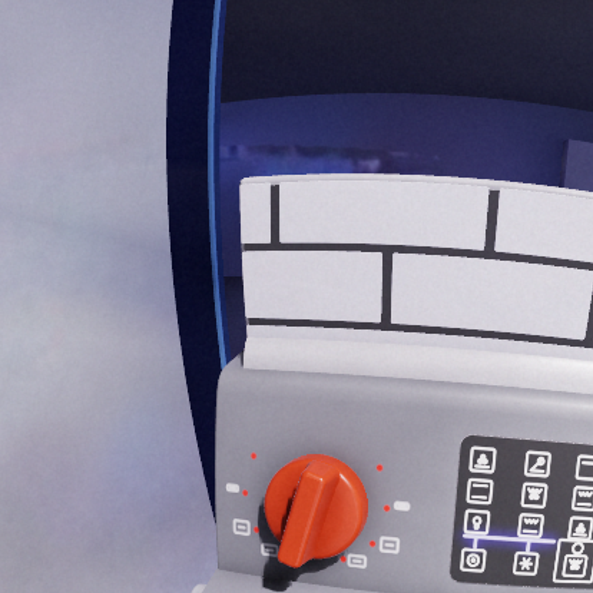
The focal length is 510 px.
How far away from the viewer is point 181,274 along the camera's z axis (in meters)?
1.103

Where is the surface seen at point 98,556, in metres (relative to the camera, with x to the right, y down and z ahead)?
(-0.398, 0.439, 0.818)

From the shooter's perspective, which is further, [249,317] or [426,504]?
[249,317]

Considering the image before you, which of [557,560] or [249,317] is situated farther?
[249,317]

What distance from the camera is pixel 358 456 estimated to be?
7.28 inches

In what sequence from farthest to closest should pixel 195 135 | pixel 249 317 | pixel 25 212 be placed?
pixel 195 135
pixel 25 212
pixel 249 317

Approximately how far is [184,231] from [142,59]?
380mm

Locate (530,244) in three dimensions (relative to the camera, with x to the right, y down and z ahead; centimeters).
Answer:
(8.2, -2.2, 16.9)

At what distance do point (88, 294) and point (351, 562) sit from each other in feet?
2.545

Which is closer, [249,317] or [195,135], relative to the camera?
[249,317]

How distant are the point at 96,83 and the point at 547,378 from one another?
87.7 centimetres

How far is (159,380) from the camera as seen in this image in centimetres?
104.0

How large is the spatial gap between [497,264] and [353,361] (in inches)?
2.62

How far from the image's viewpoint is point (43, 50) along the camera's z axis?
682mm

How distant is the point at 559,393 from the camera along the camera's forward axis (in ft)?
0.554

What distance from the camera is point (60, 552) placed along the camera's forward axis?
2.411ft

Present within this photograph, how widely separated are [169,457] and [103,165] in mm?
613

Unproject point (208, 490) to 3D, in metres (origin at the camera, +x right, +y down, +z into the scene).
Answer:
(-0.238, 0.467, 1.206)

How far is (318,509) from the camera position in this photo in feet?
0.539

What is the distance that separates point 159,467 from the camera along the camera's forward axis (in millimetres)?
1026

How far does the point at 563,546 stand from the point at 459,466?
0.053m

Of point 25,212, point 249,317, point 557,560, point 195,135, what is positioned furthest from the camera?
point 195,135

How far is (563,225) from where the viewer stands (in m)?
0.163
